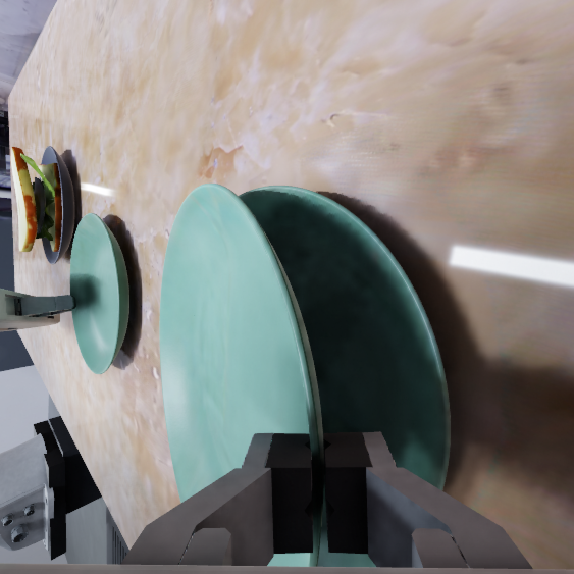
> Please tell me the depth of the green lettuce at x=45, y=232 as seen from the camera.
49.3 centimeters.
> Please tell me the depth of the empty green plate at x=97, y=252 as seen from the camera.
39.7 centimeters.
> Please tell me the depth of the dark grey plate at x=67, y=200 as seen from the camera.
44.6 centimeters.
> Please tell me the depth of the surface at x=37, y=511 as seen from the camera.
64.8 centimeters.
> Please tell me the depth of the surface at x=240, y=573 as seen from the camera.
3.5 centimeters.
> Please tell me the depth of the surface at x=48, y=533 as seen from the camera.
65.6 centimeters.
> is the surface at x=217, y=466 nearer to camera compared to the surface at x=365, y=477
No.
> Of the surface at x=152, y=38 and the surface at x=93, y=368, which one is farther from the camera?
The surface at x=93, y=368.
